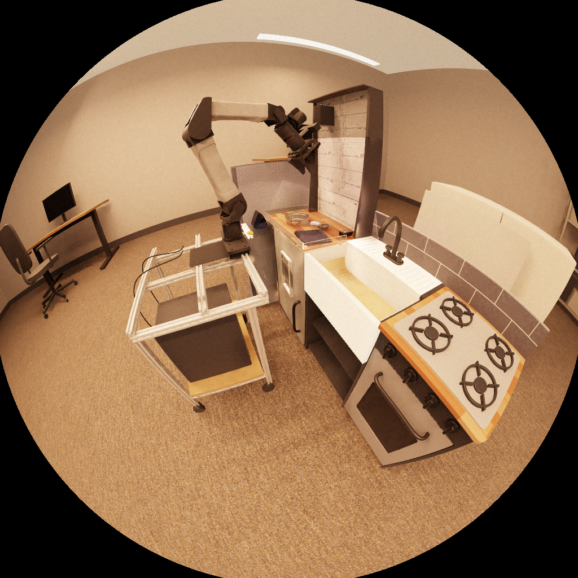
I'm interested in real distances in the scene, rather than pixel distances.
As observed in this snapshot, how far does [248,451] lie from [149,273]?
71.3 cm

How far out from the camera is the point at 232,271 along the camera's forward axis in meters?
0.860

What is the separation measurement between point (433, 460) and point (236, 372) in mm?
843

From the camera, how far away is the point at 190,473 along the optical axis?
46.5cm

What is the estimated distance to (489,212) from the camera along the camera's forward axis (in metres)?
0.581

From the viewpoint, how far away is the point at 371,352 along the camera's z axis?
17.18 inches

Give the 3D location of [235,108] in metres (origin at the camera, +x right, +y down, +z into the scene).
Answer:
(-0.147, -0.499, 0.393)

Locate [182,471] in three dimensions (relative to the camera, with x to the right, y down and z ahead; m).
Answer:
(-0.396, 0.673, 0.465)

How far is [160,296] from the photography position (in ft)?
4.203

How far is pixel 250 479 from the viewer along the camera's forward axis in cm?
47.4

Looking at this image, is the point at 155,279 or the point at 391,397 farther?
the point at 155,279

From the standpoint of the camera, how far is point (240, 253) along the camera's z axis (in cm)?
58.8

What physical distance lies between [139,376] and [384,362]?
1.077 meters

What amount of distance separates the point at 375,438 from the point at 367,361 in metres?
0.303

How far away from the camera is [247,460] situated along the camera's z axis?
532 millimetres

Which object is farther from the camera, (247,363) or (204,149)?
(247,363)

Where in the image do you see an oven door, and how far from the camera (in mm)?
(404, 431), 352 mm

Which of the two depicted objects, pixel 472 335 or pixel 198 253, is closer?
pixel 472 335
